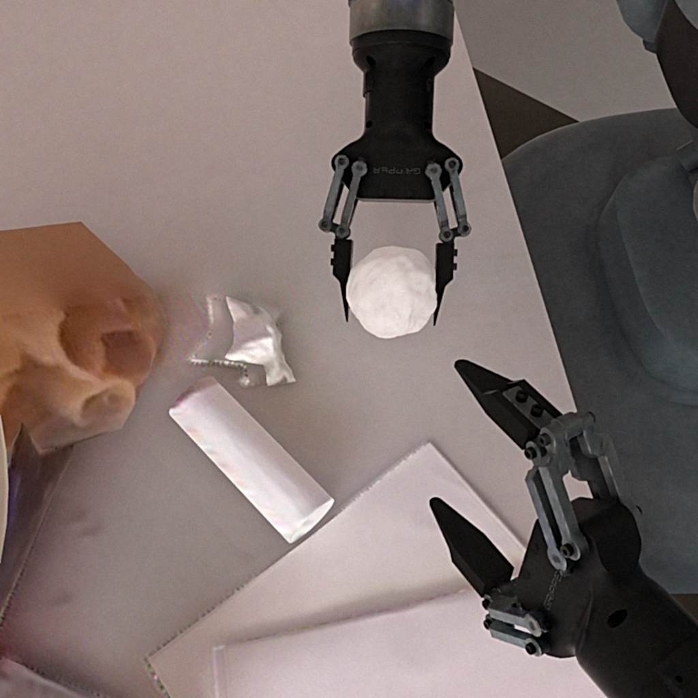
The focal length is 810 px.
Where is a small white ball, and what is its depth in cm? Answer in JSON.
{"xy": [382, 304], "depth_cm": 56.4}
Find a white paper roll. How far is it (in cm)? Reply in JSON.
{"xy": [264, 463], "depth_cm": 56.2}
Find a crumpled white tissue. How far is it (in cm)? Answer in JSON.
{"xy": [262, 335], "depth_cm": 62.5}
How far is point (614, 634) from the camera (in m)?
0.324
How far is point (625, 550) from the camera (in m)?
0.332
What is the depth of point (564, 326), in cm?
84.0
